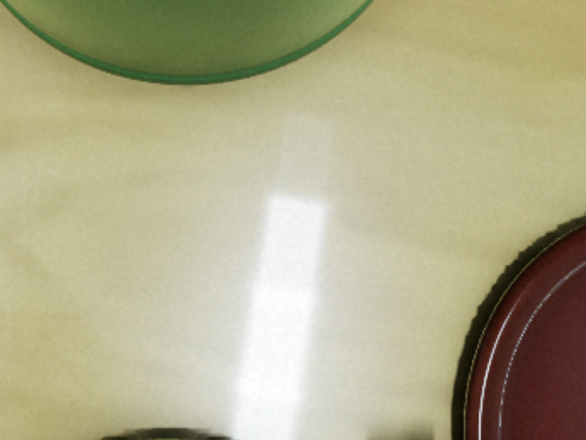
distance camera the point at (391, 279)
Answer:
12.6 cm
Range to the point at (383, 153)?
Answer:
12.7 cm
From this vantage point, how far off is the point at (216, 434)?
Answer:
12.0 cm
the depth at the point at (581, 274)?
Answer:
12.9 cm
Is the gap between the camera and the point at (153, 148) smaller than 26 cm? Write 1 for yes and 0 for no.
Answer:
1
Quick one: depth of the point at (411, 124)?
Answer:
12.8 cm
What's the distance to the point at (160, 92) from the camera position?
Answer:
12.0 cm
